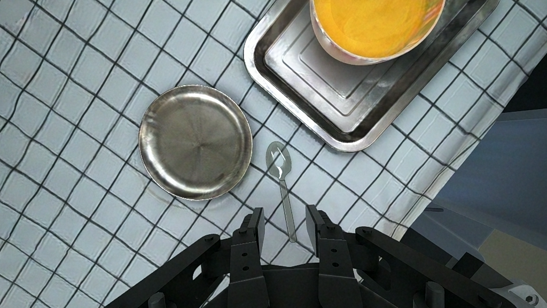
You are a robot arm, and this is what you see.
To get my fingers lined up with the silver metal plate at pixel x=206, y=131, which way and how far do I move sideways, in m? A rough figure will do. Probably 0.09m to the left.
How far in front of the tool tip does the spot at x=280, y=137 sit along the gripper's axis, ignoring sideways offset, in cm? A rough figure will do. Still 9cm.
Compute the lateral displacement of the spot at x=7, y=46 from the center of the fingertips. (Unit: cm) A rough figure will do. Roughly 34cm to the left.
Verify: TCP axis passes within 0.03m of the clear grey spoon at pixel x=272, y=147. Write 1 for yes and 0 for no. 0
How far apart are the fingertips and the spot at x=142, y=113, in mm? I'd put it at 219mm.
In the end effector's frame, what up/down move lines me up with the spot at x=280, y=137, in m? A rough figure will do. The gripper should go 0.06m up.
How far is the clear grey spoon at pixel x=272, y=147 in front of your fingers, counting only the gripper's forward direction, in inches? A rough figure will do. About 3in, forward only.
